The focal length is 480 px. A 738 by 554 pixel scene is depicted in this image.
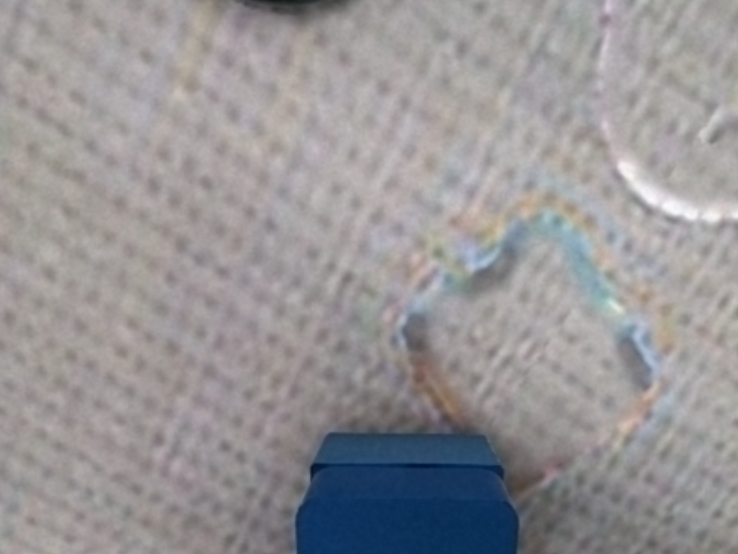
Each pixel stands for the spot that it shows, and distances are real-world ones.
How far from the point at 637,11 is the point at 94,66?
0.17m

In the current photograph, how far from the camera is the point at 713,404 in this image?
163 mm

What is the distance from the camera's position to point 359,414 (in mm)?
174

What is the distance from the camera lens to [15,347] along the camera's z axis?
0.18m

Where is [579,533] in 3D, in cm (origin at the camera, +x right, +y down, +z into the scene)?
(8.4, 10.2, 16.6)

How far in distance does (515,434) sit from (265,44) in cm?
15.6

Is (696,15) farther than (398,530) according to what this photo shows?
Yes

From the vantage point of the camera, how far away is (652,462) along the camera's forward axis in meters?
0.16

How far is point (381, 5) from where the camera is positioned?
0.573 feet

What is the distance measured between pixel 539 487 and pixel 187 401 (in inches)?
5.41

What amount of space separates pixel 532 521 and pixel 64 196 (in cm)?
20.5

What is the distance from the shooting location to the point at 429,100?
173mm

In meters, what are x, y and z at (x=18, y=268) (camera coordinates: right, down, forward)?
(-0.120, 0.002, 0.185)

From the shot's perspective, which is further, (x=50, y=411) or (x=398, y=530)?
(x=50, y=411)

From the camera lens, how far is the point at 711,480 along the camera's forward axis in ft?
0.53

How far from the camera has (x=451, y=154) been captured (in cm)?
17.2

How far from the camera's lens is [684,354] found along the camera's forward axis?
16.4 cm

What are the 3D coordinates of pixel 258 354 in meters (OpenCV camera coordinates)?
(-0.039, 0.032, 0.178)

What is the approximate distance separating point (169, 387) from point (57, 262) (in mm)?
56

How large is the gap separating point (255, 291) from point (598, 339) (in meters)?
0.12
